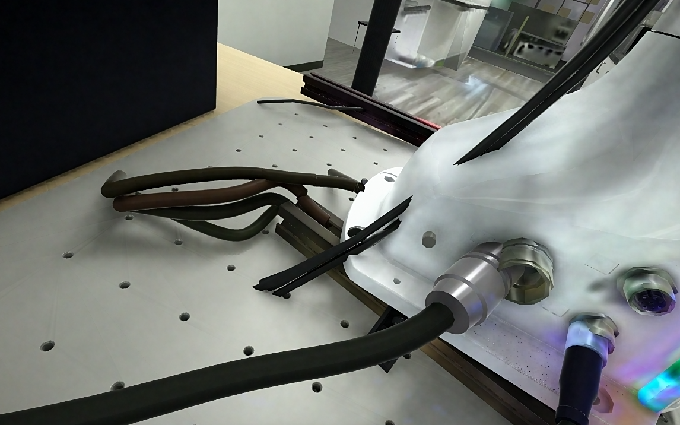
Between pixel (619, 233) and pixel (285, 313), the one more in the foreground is pixel (619, 233).
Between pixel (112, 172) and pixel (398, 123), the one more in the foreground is pixel (112, 172).
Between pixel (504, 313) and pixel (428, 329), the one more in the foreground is pixel (428, 329).
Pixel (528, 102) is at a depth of 14.9 centimetres.
